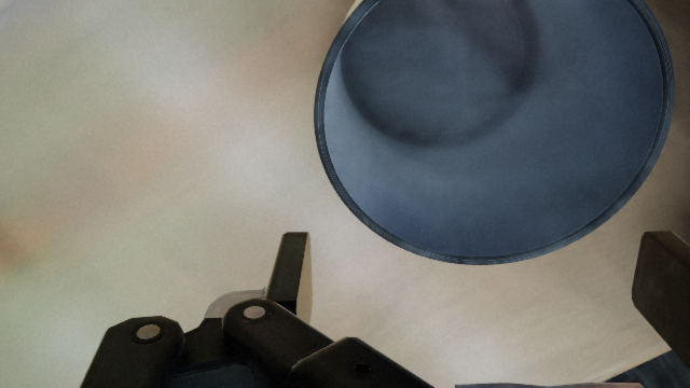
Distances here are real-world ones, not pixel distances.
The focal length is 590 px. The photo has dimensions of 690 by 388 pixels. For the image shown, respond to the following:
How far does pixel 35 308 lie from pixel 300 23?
0.166 m

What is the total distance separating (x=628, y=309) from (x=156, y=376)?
0.692 feet

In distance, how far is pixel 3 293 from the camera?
250mm

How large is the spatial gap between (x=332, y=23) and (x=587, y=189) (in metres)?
0.108

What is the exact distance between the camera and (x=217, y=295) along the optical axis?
24.8 centimetres

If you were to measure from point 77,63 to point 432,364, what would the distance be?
18.7 cm

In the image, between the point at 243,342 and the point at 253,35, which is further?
the point at 253,35

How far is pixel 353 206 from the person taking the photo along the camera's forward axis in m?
0.131

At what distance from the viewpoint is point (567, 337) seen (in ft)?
0.822

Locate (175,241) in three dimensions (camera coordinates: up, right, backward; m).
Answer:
(-0.019, -0.069, -0.239)

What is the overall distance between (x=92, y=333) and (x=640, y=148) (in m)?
0.227

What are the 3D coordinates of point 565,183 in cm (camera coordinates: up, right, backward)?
(0.3, 5.6, -14.9)

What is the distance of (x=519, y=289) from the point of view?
243 mm

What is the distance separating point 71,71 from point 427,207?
142 mm

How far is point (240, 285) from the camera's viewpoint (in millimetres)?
246

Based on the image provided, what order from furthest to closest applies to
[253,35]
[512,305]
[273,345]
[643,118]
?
[512,305] → [253,35] → [643,118] → [273,345]

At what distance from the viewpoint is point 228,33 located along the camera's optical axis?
20.9cm

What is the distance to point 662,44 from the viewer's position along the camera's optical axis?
0.377 ft

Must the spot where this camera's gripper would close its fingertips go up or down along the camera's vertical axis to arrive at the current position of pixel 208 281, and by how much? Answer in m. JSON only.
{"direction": "down", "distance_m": 0.023}

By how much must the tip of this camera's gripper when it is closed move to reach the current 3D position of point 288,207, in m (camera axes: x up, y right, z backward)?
(0.009, -0.056, -0.064)

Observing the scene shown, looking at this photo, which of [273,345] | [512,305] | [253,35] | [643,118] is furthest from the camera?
[512,305]

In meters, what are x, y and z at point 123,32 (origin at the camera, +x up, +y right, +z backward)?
(0.057, -0.079, -0.210)

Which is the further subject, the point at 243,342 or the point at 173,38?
the point at 173,38

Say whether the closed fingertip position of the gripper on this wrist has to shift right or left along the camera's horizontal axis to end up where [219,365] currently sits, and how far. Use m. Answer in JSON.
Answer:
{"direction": "left", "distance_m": 0.056}

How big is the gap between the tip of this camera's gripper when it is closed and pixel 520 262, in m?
0.080

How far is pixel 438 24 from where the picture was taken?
20.3cm

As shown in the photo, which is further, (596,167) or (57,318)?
(57,318)
